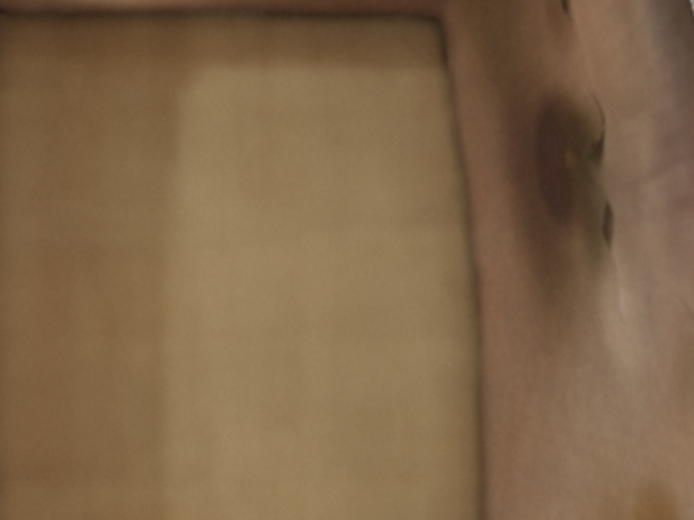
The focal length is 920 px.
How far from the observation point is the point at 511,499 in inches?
20.04

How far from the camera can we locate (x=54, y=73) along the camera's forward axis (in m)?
0.585

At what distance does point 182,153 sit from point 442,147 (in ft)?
0.545

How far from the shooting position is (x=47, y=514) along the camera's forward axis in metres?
0.567

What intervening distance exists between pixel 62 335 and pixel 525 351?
0.286 metres

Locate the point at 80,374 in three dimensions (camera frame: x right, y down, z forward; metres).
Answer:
(-0.166, 0.071, 0.573)

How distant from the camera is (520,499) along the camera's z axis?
492 mm

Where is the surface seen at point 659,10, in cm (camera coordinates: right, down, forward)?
(9.8, -7.9, 28.7)

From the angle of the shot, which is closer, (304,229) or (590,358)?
(590,358)

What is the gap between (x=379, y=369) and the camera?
57.7 cm

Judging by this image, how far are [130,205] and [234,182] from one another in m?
0.067

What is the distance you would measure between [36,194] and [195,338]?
0.136 m

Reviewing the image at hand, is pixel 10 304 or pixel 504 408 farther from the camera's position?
pixel 10 304

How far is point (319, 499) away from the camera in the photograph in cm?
57.1

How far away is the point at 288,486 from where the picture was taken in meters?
0.571

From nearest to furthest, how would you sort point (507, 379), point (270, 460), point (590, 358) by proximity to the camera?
point (590, 358) → point (507, 379) → point (270, 460)

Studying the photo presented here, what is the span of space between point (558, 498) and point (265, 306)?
0.224m

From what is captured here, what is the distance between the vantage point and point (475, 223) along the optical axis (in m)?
0.568

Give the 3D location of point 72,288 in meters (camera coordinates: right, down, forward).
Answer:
(-0.172, 0.018, 0.576)

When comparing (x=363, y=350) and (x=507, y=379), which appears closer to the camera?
(x=507, y=379)

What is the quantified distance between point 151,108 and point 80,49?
0.195ft

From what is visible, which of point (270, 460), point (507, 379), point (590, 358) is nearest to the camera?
point (590, 358)

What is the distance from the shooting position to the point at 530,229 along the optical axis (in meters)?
0.467
